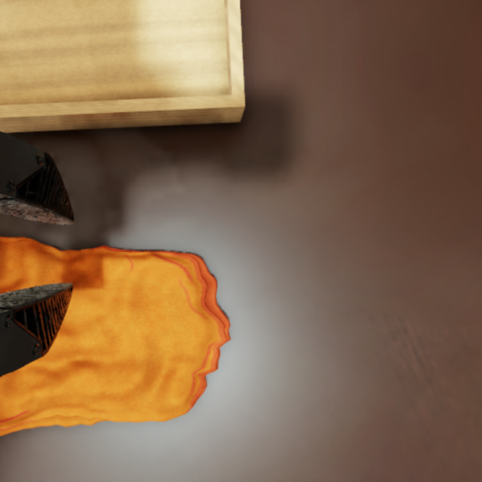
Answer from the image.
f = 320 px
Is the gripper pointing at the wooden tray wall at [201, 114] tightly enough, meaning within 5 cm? No
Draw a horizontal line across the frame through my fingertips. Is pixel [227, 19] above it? Yes
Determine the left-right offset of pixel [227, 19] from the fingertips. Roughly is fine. Right: 10 cm
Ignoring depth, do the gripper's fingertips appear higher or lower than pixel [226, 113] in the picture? Lower
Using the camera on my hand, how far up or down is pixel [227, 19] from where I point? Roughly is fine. Up: 16 cm
